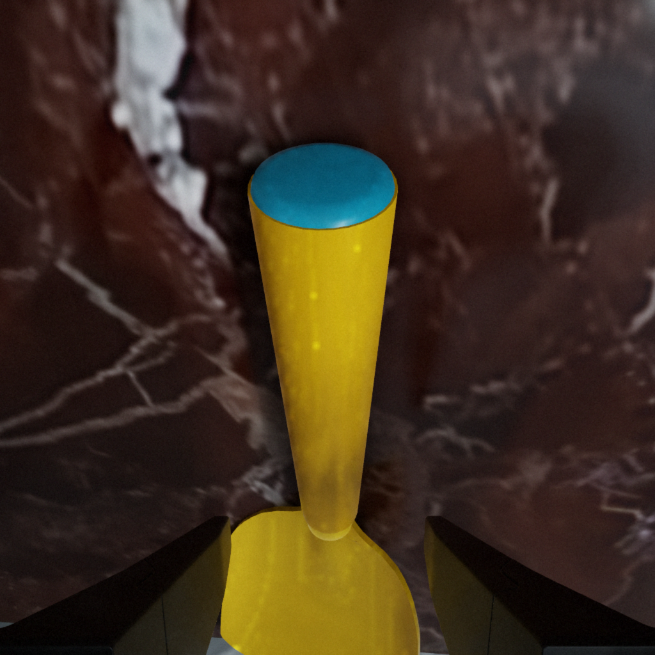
What is the distance between the camera and the surface at (488, 620) in cm? Return JSON.
Answer: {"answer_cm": 12.9}
Work out which of the surface at (564, 16) and the surface at (6, 368) is closer to the camera. Return JSON.
Answer: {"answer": "surface at (564, 16)"}
Any idea how far the surface at (615, 607) is from the surface at (564, 16) in cm? Return JSON.
Answer: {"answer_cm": 21.1}
From where the camera is, is the surface at (87, 192) the more distant one compared to the surface at (615, 607)? Return JSON.
Answer: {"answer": false}
How far off is the surface at (176, 410) from the surface at (481, 508) in cm? Return JSON.
Answer: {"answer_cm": 9.5}
